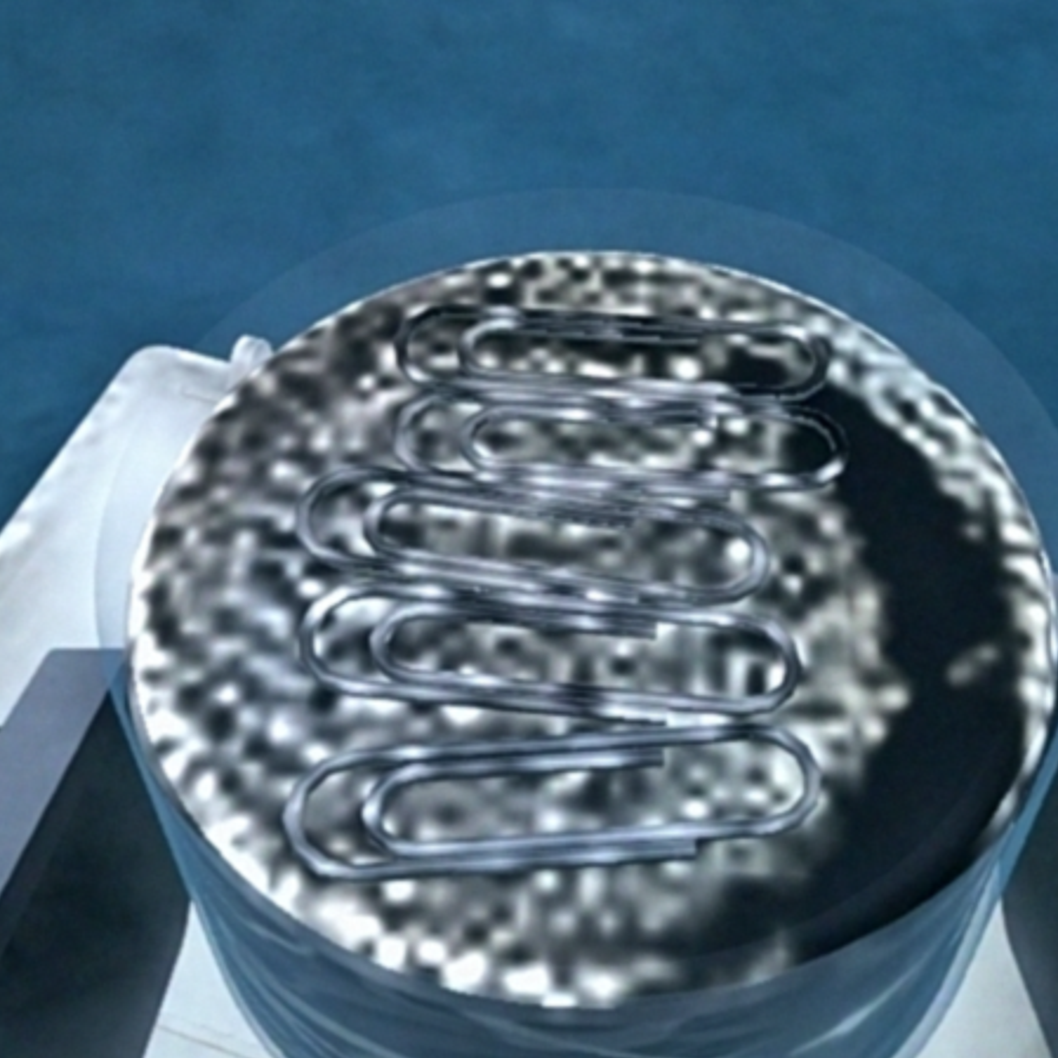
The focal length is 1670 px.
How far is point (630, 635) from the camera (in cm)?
9.6
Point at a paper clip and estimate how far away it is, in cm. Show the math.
Position in the image: (474, 858)
Opposite edges: (282, 821), (819, 783)
Span in pixels = sqrt((819 - 282)^2 + (821 - 783)^2) = 538 px
Actual span ≈ 2.9 cm
Distance from the camera = focal length * actual span / span in pixels = 1670 * 2.9 / 538 = 9.0 cm
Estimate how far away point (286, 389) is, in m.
0.109
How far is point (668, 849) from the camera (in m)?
0.087
